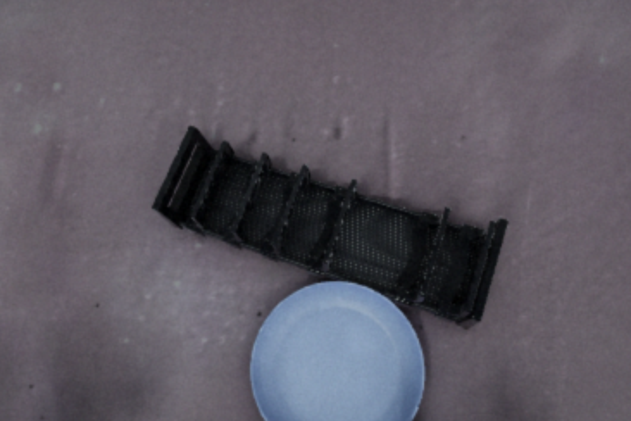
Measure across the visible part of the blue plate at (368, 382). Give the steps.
True span ≈ 19.9 cm
Edge pixels: (249, 371), (424, 371)
Span in pixels = 424 − 249 = 175 px
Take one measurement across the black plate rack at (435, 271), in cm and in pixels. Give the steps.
True span ≈ 39.7 cm
Edge pixels: (165, 178), (492, 275)
Span in pixels = √((492 − 165)² + (275 − 178)²) = 341 px
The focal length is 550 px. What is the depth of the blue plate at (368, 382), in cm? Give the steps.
Depth = focal length × true span ÷ span in pixels = 550 × 19.9 ÷ 175 = 62.5 cm
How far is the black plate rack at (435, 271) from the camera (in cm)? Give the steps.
Depth = focal length × true span ÷ span in pixels = 550 × 39.7 ÷ 341 = 64.0 cm
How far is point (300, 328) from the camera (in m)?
0.670
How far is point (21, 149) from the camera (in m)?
0.807
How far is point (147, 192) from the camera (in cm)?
75.9
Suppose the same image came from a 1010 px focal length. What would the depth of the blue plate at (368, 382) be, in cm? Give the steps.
Depth = focal length × true span ÷ span in pixels = 1010 × 19.9 ÷ 175 = 114.9 cm
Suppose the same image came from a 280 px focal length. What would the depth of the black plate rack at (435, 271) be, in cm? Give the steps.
Depth = focal length × true span ÷ span in pixels = 280 × 39.7 ÷ 341 = 32.6 cm
